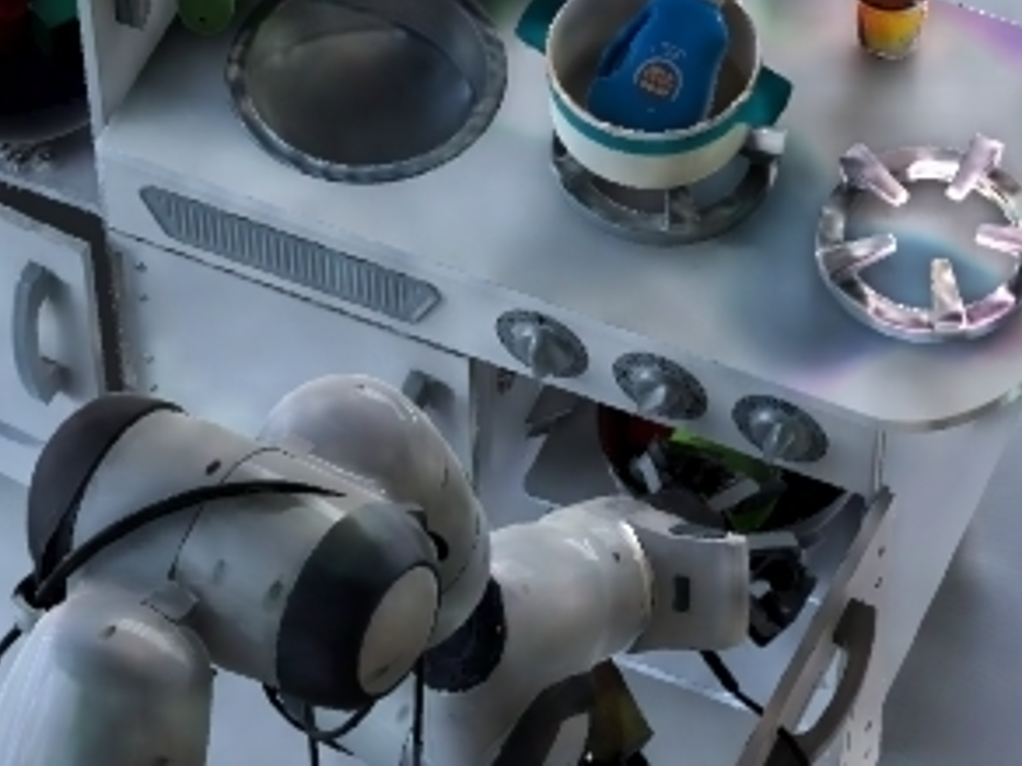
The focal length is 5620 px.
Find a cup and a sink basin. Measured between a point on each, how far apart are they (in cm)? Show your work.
Cup: pixel (894, 5), depth ≈ 334.8 cm
Sink basin: pixel (309, 82), depth ≈ 338.7 cm
Offset across the image ≈ 35.3 cm
Depth offset = 338.7 − 334.8 = 3.9 cm
Straight-line distance = √(offset across the image² + depth offset²) = √(35.3² + 3.9²) = 35.5 cm
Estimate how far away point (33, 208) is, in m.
3.738
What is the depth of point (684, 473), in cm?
329.3
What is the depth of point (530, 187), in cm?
327.7
